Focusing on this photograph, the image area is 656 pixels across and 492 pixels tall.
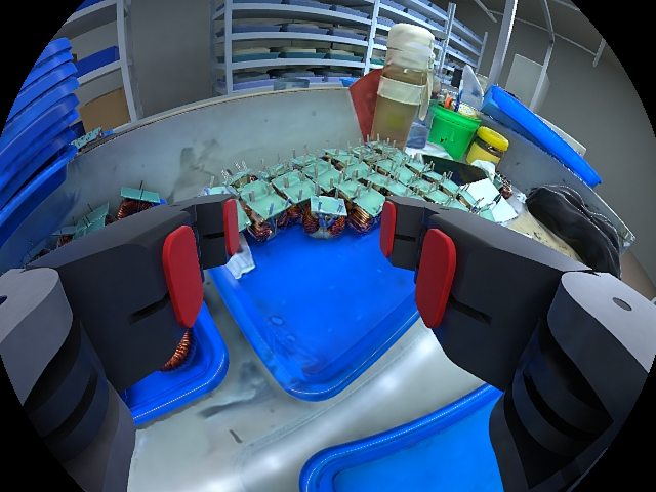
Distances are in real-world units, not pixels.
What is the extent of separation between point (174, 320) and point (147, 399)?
0.472 ft

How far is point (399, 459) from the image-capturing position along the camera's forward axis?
0.115m

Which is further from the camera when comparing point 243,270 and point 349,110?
point 349,110

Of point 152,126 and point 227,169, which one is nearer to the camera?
point 152,126

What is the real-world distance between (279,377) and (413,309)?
11.3cm

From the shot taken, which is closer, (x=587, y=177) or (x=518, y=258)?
(x=518, y=258)

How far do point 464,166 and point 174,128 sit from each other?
1.627ft

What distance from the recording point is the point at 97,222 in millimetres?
166

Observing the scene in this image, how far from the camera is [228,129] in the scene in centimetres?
25.8

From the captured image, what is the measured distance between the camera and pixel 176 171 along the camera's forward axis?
248 mm

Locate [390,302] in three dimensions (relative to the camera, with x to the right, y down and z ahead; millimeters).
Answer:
(56, 52, 208)

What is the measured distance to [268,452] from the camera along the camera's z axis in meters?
0.116

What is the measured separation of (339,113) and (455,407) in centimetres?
40.3

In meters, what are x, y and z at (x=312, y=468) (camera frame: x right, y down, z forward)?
(-0.009, 0.128, 0.094)

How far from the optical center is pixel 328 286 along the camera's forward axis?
214 millimetres

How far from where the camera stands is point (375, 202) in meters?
0.236

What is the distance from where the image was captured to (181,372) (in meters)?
0.143
